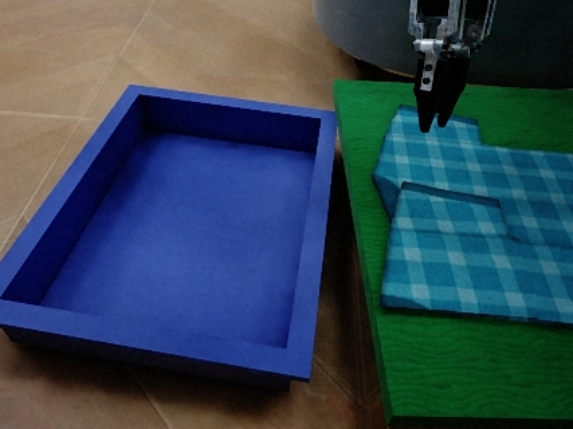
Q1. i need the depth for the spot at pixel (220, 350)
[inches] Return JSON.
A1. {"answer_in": 14.9}

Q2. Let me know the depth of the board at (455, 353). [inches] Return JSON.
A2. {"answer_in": 14.3}

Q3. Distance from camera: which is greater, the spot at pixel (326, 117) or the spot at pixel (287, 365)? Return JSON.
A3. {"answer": "spot at pixel (326, 117)"}

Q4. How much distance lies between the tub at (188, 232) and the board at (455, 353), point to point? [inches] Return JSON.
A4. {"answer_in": 12.4}

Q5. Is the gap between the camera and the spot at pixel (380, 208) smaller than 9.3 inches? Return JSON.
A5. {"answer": false}

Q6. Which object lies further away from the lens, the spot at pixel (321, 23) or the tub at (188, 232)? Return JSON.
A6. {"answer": "spot at pixel (321, 23)"}

